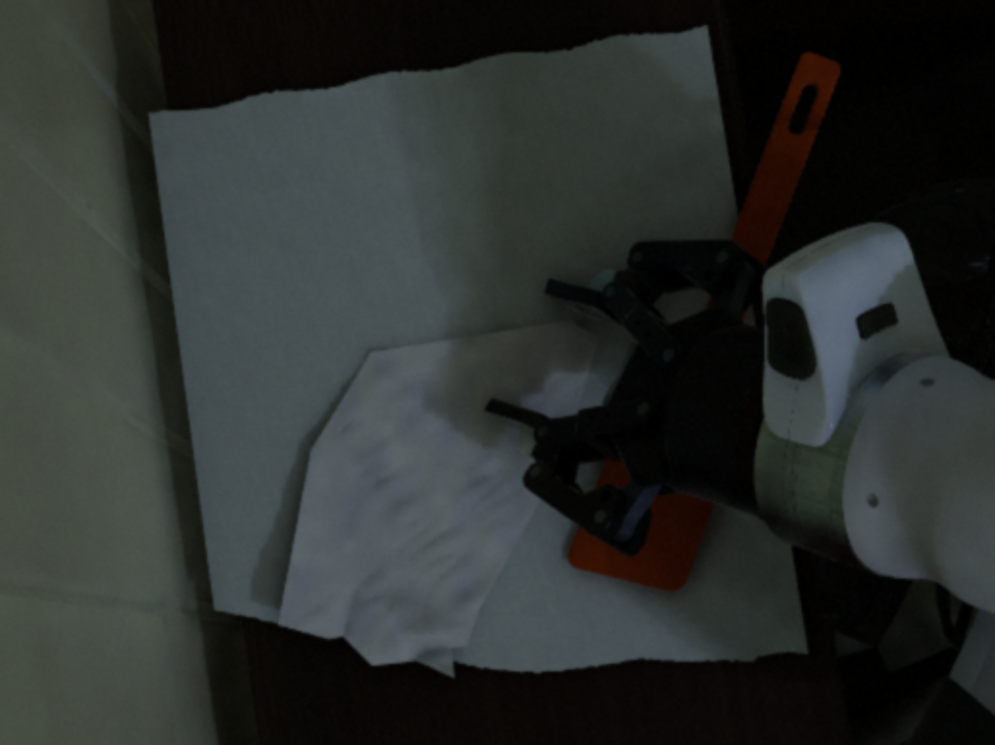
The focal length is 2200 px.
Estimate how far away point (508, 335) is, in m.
1.034
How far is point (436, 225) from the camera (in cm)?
104.2
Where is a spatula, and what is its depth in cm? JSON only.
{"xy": [769, 188], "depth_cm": 103.3}
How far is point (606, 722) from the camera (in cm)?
101.9
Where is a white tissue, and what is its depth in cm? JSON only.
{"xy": [391, 459], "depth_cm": 102.8}
